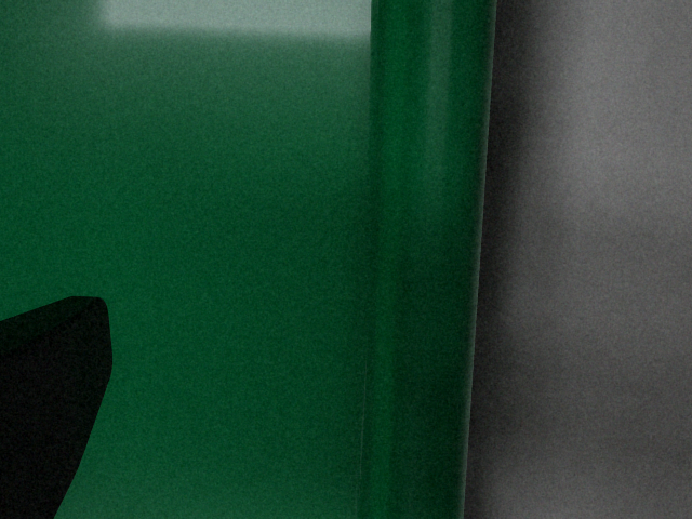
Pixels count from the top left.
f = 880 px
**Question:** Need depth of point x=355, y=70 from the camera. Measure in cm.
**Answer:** Estimated at 15.9 centimeters.

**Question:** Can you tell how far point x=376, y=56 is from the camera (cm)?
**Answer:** Depth: 15.7 centimeters.

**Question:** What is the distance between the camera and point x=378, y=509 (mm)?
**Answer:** About 164 millimeters.

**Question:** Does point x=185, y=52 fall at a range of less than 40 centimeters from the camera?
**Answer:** yes

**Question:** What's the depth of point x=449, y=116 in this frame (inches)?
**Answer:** 5.2 inches, roughly.

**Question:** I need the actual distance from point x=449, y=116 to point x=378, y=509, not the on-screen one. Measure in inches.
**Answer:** They're about 3.0 inches apart.

